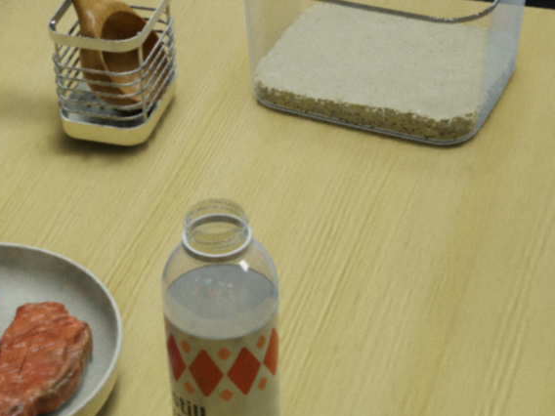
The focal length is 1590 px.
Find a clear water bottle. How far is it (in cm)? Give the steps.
Position in the image: (204, 296)
Edges: (166, 348), (280, 345)
Size in the image = √((280 - 166)² + (348 - 345)²) = 114 px
Physical size ≈ 6.6 cm
Depth = focal length × physical size / size in the image = 1590 × 6.6 / 114 = 92.1 cm
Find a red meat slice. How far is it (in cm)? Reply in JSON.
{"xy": [12, 391], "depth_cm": 102.3}
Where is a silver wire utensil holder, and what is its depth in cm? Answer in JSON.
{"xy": [104, 125], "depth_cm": 124.9}
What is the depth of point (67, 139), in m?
1.278
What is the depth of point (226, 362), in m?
0.894
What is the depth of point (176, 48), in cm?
137.5
